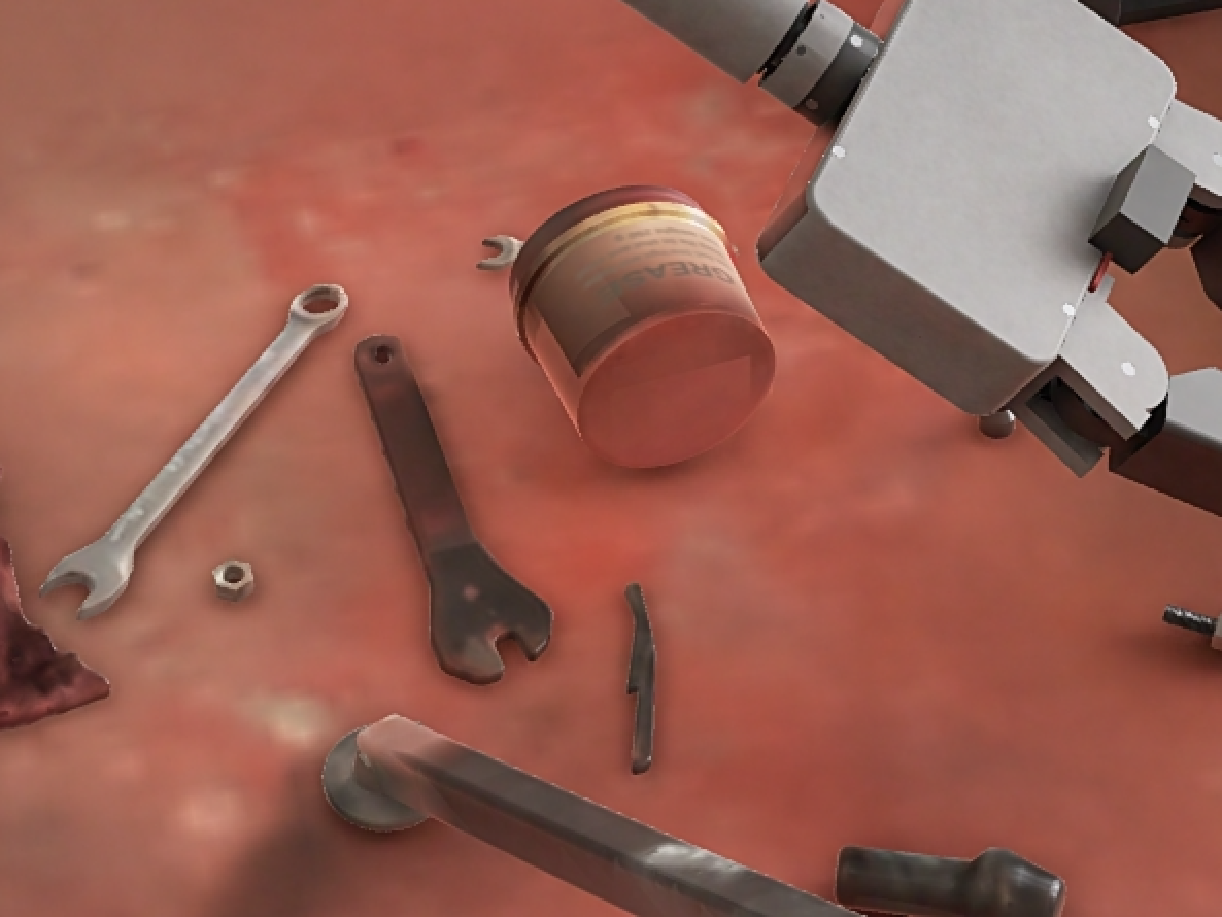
the small grease tin at (685, 322) width (real) = 0.1 m
measured depth of the dark cone wrench at (456, 604) = 1.7 m
far object the silver combination wrench at (114, 547) vs the bike repair stand at (549, 827) = The silver combination wrench
the bent metal strip at (641, 763) distance to camera = 1.6 m
the small grease tin at (685, 322) distance from viewpoint = 1.7 m
